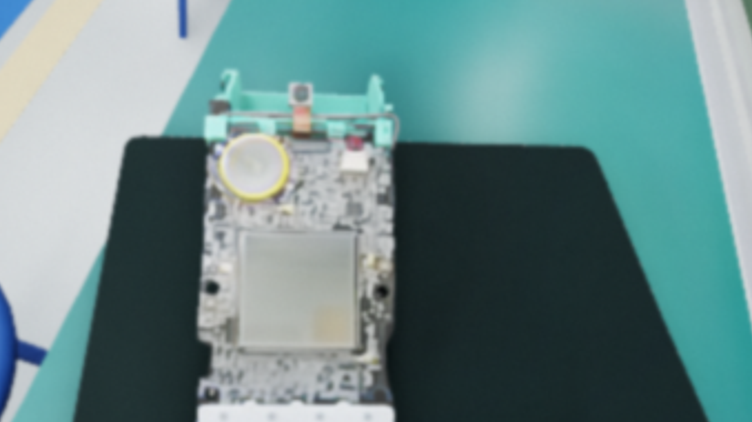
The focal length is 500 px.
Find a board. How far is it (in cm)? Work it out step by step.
Pixel: (296, 280)
Endpoints: (199, 293), (394, 298)
Size in the image = √((394 - 199)² + (298 - 293)²) = 195 px
Actual size ≈ 6.8 cm
Distance from the camera = focal length · actual size / size in the image = 500 · 6.8 / 195 = 17.4 cm
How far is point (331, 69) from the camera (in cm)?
28.3
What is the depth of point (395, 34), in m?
0.301
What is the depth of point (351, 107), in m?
0.233
